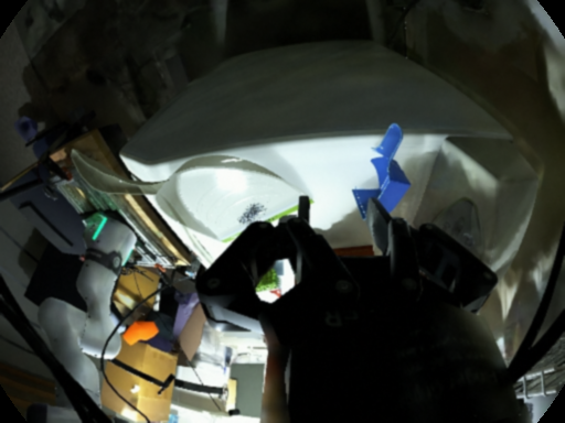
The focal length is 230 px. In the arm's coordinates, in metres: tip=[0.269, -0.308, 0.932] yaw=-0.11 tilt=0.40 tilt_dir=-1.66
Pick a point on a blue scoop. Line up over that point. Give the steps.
Blue scoop: at (392, 193)
Spot straight below the gripper: (303, 42)
Offset right in the image ≈ 0.080 m
Offset up in the image ≈ -0.048 m
Image right, in the arm's axes = (cos(yaw), sin(yaw)) = (cos(-0.11), sin(-0.11)) = (0.994, -0.110)
Image up, in the arm's axes = (-sin(yaw), cos(yaw)) = (0.110, 0.994)
Move = offset right · image right + offset up · image up = 0.080 · (0.994, -0.110) + (-0.048) · (0.110, 0.994) = (0.074, -0.057) m
New position = tip + move = (0.269, -0.308) + (0.074, -0.057) = (0.343, -0.365) m
Distance to move = √(0.074² + (-0.057)²) = 0.093 m
Lined up already (within 0.02 m)? 0.093 ≥ 0.02, so no
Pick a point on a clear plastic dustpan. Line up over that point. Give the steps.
Clear plastic dustpan: at (196, 201)
Spot straight below the gripper: (303, 42)
Offset right in the image ≈ -0.191 m
Offset up in the image ≈ -0.117 m
Image right, in the arm's axes = (cos(yaw), sin(yaw)) = (cos(-0.11), sin(-0.11)) = (0.994, -0.110)
Image up, in the arm's axes = (-sin(yaw), cos(yaw)) = (0.110, 0.994)
Move = offset right · image right + offset up · image up = -0.191 · (0.994, -0.110) + (-0.117) · (0.110, 0.994) = (-0.203, -0.095) m
New position = tip + move = (0.269, -0.308) + (-0.203, -0.095) = (0.066, -0.403) m
Distance to move = √((-0.203)² + (-0.095)²) = 0.224 m
Lined up already (within 0.02 m)? 0.224 ≥ 0.02, so no
